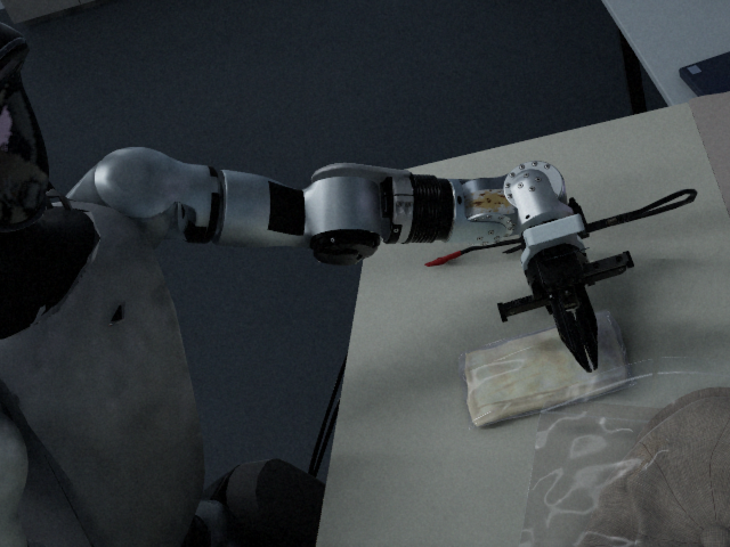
Query: What is the depth value of the point at [530, 251]?
Result: Close to 83.6 centimeters.
Query: Find which of the point at [225, 340] and the point at [467, 210] lies farther from the camera.
Result: The point at [225, 340].
Query: Given the point at [51, 528] and the point at [260, 262], return the one closer to the camera.
Result: It looks like the point at [51, 528] is nearer.
Query: How far into the scene is the point at [444, 478], counting from the camera?
Result: The point at [444, 478] sits about 80.4 centimeters away.
